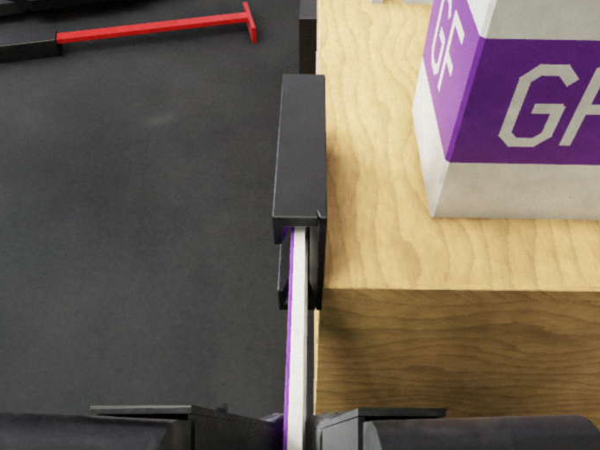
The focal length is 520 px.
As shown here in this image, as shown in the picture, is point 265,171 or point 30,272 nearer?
point 30,272

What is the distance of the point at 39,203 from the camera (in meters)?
0.328

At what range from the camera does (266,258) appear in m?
0.299

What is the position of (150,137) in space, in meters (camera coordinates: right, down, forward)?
(-0.106, -0.062, 0.368)

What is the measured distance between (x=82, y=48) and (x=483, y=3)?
0.417m

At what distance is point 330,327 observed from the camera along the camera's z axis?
0.149 metres

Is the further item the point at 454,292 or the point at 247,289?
the point at 247,289

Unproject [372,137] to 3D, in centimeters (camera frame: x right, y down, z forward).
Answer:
(2.4, -2.9, 17.1)

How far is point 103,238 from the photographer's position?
309 mm

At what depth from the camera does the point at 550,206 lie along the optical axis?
5.61 inches

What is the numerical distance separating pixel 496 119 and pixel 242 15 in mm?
376

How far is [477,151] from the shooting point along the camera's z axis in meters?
0.128

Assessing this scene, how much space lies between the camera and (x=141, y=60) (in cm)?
43.1

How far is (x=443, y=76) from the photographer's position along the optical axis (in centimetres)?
13.6

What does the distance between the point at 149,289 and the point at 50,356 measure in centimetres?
5.8

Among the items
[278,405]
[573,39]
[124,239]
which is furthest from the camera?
[124,239]

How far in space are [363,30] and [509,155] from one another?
0.362 feet
